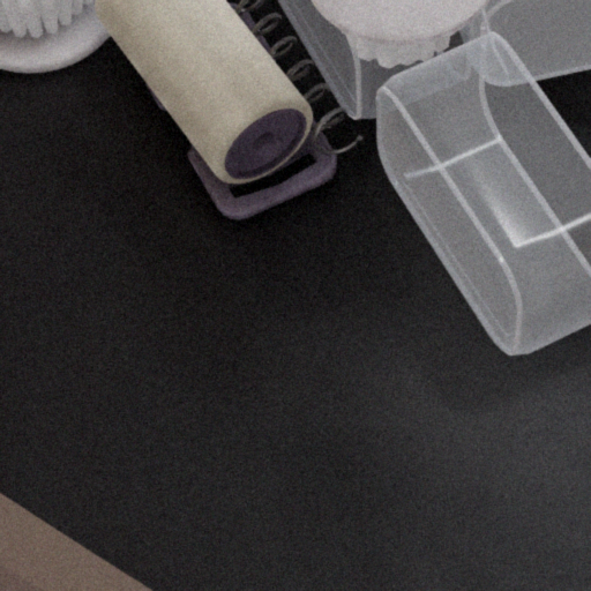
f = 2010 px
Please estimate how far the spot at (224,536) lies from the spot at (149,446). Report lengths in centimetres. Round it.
3 centimeters
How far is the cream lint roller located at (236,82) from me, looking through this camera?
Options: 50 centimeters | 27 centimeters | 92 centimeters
50 centimeters
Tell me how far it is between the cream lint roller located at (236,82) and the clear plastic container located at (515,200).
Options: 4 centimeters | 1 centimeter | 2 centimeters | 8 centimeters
8 centimeters
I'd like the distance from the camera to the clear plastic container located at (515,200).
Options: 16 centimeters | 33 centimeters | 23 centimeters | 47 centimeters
47 centimeters
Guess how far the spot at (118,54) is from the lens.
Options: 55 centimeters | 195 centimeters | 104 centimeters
55 centimeters
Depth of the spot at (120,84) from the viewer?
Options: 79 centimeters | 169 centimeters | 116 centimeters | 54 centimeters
54 centimeters
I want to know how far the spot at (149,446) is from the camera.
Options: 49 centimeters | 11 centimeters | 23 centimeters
49 centimeters
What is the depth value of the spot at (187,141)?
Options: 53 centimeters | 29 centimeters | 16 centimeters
53 centimeters
